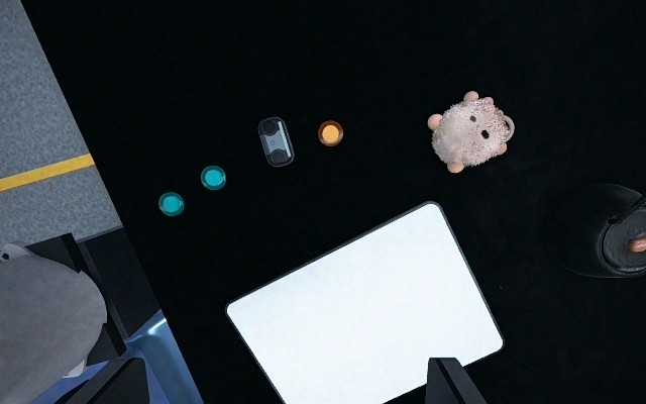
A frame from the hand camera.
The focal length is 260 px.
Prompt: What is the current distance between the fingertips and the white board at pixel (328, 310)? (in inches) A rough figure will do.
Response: My estimate: 10 inches.

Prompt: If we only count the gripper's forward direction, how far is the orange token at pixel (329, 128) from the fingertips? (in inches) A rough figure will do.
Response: About 9 inches along the axis.

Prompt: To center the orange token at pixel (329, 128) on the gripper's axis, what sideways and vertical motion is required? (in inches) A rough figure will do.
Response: Shift 1 inch right and 4 inches up.

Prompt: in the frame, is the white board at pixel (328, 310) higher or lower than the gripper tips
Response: In the frame, the white board at pixel (328, 310) appears higher than the gripper tips.

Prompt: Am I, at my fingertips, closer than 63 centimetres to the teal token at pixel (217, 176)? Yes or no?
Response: yes

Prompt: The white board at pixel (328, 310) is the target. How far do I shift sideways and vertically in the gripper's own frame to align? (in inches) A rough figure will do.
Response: Move the gripper 1 inch right and 5 inches down.

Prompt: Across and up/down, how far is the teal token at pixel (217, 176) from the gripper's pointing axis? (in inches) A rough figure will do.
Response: To line the gripper up with the teal token at pixel (217, 176) in its own frame, it should move 4 inches left and 2 inches up.

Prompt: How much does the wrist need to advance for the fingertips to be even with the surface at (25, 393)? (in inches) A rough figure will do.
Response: 6 inches or so.

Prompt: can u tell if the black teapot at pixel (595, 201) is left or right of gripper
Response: For the black teapot at pixel (595, 201), it's right.

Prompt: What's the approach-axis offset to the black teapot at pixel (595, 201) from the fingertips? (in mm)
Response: Something like 204 millimetres.

